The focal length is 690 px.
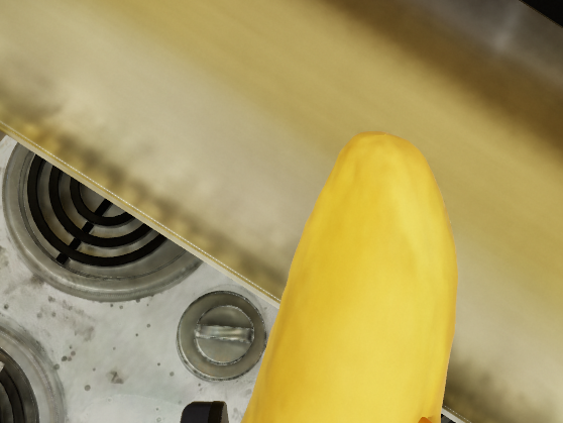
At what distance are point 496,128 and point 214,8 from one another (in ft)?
0.316

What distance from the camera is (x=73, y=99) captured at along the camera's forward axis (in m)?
0.196

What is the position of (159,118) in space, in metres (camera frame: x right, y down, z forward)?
(-0.034, -0.027, 0.199)

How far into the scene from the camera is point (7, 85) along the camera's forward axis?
0.639 ft

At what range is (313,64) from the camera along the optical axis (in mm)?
211

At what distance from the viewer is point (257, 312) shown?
43.0 cm

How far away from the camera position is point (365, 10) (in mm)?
219

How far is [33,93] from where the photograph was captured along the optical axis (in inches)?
7.68

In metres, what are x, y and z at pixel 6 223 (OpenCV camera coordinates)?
(-0.159, 0.006, 0.417)

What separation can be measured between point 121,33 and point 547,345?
15.4cm

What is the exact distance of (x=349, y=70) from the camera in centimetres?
21.2

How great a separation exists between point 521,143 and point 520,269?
40 millimetres

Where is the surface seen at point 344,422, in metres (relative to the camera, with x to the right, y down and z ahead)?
(0.008, 0.025, 0.086)

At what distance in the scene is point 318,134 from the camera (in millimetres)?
205

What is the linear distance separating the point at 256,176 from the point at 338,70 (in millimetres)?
43

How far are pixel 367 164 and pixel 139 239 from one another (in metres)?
0.352

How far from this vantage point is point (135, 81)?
20.1 cm

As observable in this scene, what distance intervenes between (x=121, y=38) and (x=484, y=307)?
0.431ft
